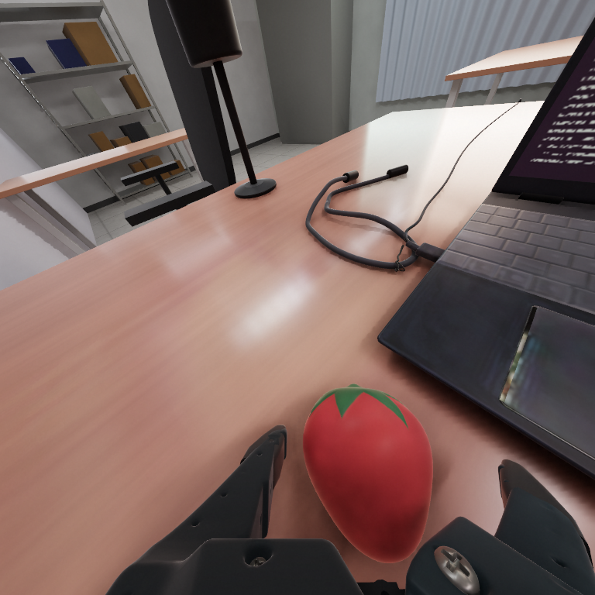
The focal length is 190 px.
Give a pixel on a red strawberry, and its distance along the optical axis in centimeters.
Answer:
(369, 478), 6.1 centimeters

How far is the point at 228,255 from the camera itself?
9.84 inches

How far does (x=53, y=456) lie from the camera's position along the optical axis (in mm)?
125

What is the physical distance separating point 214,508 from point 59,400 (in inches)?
7.89

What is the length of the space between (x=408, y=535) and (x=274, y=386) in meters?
0.09

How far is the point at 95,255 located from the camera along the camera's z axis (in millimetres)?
315

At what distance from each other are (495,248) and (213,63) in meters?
0.42

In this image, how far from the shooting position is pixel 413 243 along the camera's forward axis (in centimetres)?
18.4

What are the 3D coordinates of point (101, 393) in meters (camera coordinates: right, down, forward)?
(-0.157, 0.076, 0.150)

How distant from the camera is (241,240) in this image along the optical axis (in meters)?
0.27

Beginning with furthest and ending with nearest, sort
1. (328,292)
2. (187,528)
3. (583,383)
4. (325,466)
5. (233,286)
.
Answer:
(233,286)
(328,292)
(583,383)
(325,466)
(187,528)

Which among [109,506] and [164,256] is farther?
[164,256]

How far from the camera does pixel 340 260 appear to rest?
0.21m

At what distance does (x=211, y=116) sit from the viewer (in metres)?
0.58

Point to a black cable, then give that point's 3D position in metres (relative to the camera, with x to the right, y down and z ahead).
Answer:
[353,173], at (0.097, -0.214, 0.325)

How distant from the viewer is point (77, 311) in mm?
223

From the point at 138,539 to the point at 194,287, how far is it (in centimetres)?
18.5

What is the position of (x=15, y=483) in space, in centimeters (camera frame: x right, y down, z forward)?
(-17.9, 11.8, 11.9)

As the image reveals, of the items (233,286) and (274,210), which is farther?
(274,210)
